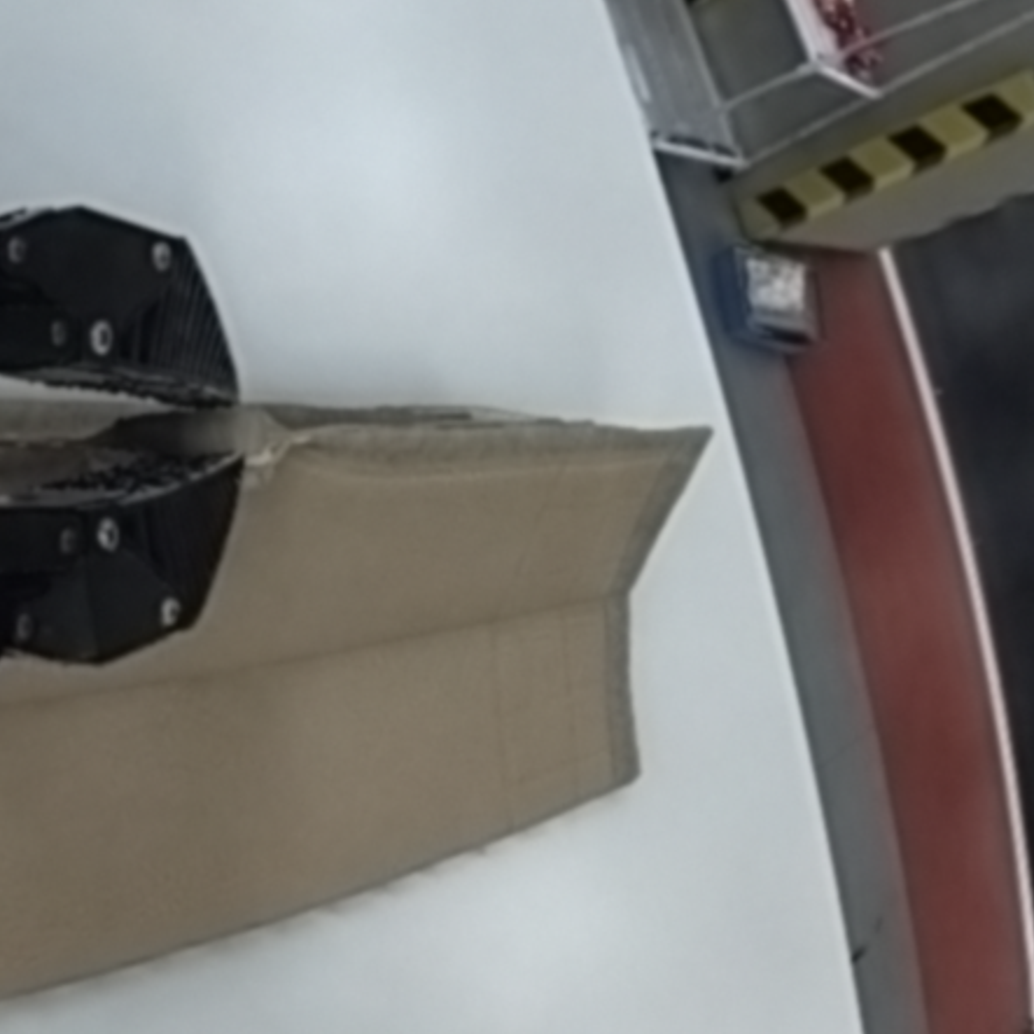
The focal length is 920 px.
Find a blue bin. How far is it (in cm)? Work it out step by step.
Location: (790, 306)
Edges: (763, 249), (778, 349)
Size in the image = √((778 - 763)² + (349 - 249)²) = 101 px
Real size ≈ 23.6 cm
Depth = focal length × real size / size in the image = 920 × 23.6 / 101 = 215.0 cm
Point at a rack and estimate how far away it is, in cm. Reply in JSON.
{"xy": [682, 108], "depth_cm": 196.3}
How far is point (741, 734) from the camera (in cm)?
43.6
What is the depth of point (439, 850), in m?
0.29
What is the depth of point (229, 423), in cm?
19.5
